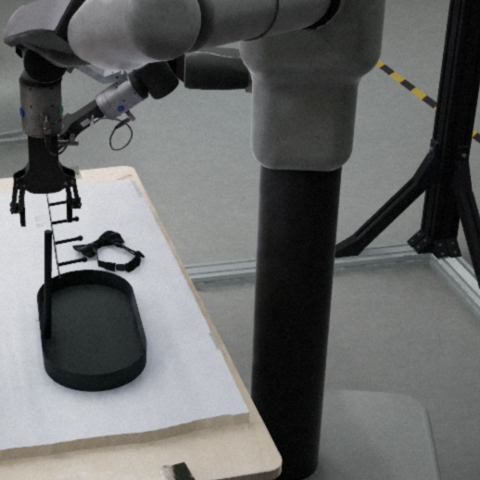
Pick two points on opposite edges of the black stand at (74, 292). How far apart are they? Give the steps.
Real span: about 15.6 cm
Endpoints: (37, 296), (131, 286)
Span in pixels = sqrt((131 - 37)^2 + (296 - 286)^2) = 95 px
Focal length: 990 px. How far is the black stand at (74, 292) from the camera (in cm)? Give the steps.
Distance from the camera = focal length * real span / span in pixels = 990 * 15.6 / 95 = 162.6 cm
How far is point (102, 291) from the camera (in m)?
1.673
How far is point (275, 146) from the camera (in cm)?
148.9
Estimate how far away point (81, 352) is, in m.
1.517
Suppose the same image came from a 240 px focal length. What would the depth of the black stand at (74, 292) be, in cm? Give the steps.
Distance from the camera = focal length * real span / span in pixels = 240 * 15.6 / 95 = 39.4 cm
